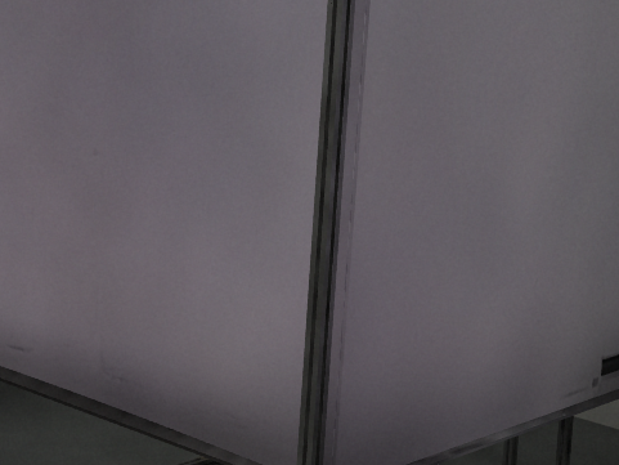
**Question:** So how far away from us is pixel (559, 284) in this picture? Report lengths in m.
**Answer:** 3.02 m

**Question:** depth from camera for pixel (367, 63)
Report lengths in m.
**Answer:** 2.48 m

**Question:** depth of pixel (363, 155)
Report lengths in m.
**Answer:** 2.52 m

**Question:** Tell me the distance from the camera to pixel (546, 7). Report lengths in m.
**Answer:** 2.83 m

